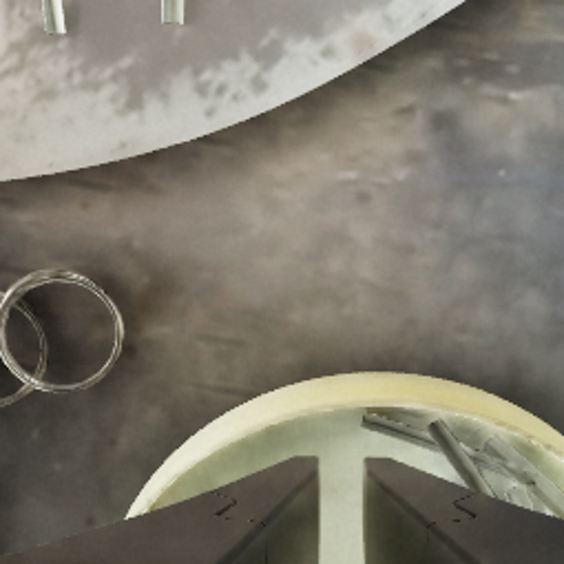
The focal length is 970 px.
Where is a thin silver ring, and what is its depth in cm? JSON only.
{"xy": [25, 377], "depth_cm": 17.2}
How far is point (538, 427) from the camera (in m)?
0.17
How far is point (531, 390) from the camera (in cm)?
17.8
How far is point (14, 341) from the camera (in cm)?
17.7
